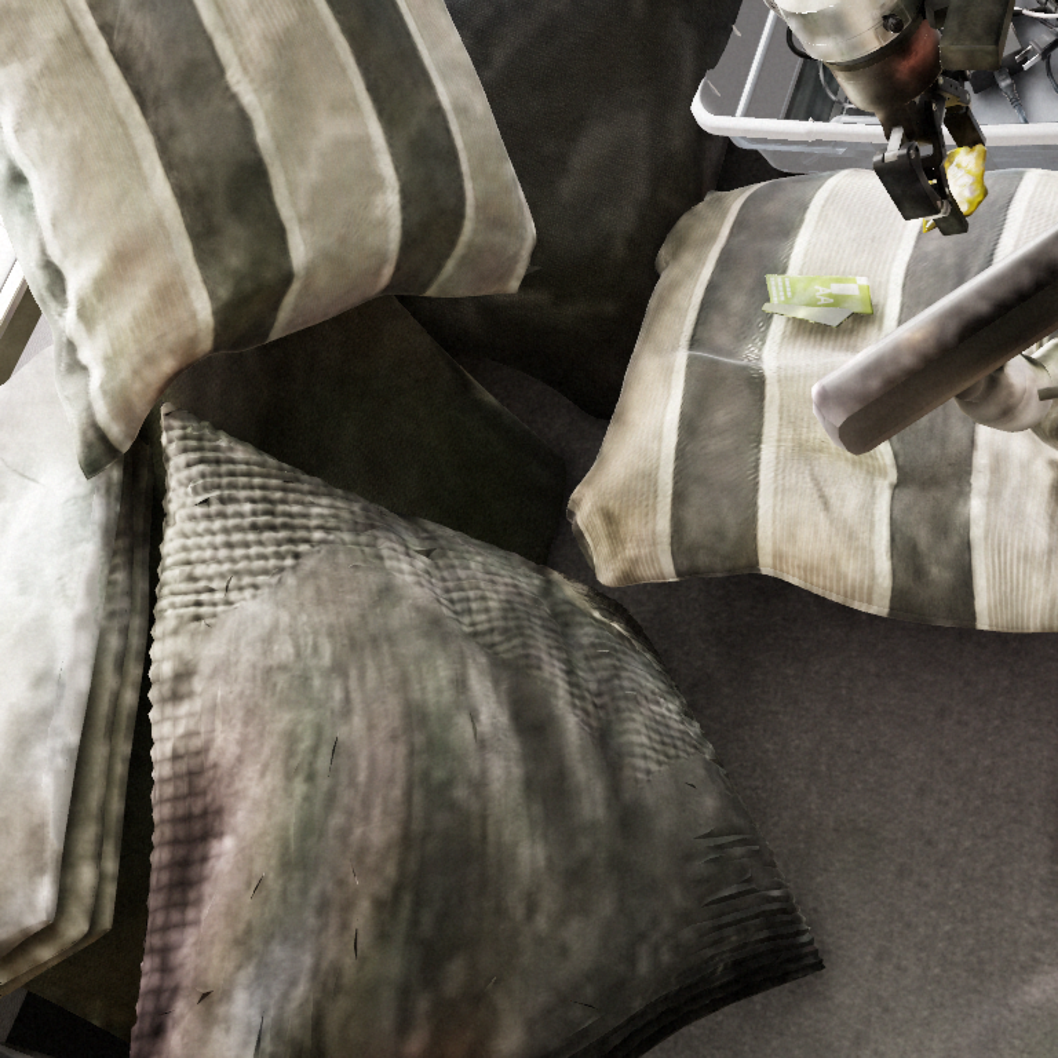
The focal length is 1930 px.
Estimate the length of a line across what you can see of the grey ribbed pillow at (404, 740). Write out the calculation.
True size ~ 41.9 cm
Opposite edges: (151, 729), (717, 755)
Apparent size = sqrt((717 - 151)**2 + (755 - 729)**2) = 567 px
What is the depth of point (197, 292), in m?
1.333
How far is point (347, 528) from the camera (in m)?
1.367
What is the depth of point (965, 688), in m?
1.496
